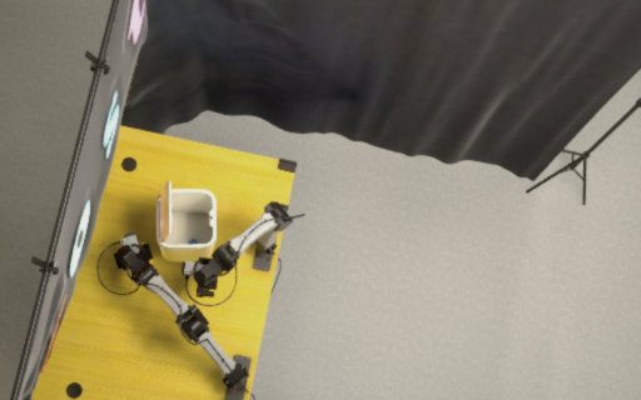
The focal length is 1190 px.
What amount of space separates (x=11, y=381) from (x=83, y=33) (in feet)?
5.403

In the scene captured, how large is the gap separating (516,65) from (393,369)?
5.193ft

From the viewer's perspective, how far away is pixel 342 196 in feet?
18.045

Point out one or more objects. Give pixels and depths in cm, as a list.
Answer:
- white garbage bin (187,221): 463.5 cm

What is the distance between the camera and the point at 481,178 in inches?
220.09

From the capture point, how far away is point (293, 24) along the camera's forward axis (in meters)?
4.429

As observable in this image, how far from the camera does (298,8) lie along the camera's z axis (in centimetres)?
428.4

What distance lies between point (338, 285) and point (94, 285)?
127.1cm

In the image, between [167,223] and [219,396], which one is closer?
[167,223]

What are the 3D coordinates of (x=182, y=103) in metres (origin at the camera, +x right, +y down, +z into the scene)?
(-0.607, -0.426, 5.227)

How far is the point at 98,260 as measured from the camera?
4.364 metres

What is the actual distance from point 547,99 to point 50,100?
227.1cm

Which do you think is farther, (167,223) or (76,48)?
(76,48)

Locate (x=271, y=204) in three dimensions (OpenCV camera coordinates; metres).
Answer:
(-0.175, 0.015, 4.214)

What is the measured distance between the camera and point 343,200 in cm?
549.6

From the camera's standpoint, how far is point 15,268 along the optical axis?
5.267 metres

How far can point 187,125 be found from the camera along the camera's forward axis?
18.101 feet

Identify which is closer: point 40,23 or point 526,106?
point 526,106
